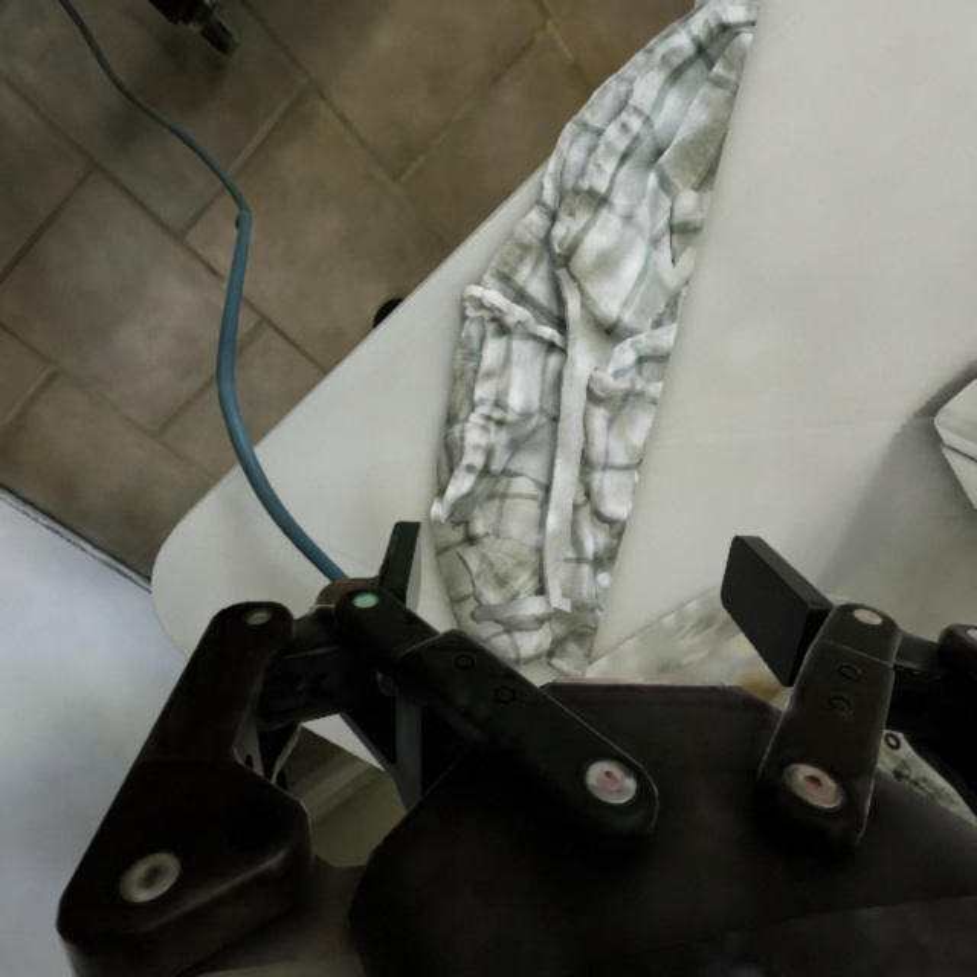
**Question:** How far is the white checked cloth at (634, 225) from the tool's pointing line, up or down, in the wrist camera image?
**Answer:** Up 9.2 centimetres

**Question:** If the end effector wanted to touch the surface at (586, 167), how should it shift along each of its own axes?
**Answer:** Right 2.1 centimetres / up 11.3 centimetres / forward 12.0 centimetres

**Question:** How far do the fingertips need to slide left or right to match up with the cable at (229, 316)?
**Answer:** Left 16.7 centimetres

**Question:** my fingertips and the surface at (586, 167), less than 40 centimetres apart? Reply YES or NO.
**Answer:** YES

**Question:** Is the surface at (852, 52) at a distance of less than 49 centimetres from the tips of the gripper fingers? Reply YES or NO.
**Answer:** YES

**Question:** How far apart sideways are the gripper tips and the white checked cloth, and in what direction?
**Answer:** Right 4.6 centimetres

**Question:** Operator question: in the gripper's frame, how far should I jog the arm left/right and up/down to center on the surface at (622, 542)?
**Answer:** Right 6.3 centimetres / down 8.4 centimetres

